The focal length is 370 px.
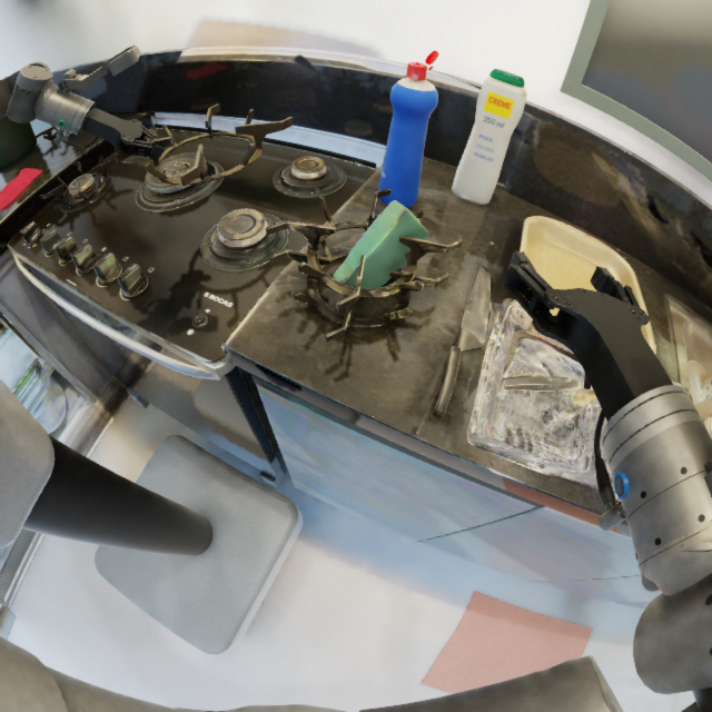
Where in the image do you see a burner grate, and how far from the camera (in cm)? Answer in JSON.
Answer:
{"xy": [417, 248], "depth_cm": 41.2}

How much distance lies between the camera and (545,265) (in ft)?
1.68

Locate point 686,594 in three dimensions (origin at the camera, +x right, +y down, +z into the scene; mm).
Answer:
(138, 100, 85)

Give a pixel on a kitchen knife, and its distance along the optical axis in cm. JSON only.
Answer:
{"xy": [475, 306], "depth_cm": 46.8}

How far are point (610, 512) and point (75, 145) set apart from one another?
2.487 feet

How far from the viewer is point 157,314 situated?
484 mm

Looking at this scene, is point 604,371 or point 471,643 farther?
point 471,643

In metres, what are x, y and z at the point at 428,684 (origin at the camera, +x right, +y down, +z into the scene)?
(0.237, 1.071, 0.845)

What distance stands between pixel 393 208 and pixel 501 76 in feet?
1.00

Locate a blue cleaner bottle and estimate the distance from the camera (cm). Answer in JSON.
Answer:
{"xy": [402, 162], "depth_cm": 49.1}

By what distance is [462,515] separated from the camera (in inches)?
22.64

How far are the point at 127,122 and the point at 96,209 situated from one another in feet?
0.96

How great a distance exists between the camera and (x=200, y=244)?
22.20 inches

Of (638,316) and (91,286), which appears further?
(91,286)

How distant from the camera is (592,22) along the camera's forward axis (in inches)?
12.59

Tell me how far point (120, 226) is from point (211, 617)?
0.95 metres

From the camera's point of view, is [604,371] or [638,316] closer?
[604,371]

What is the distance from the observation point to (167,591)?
75.5 centimetres

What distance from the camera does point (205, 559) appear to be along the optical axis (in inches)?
32.25

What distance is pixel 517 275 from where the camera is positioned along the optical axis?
0.742 feet
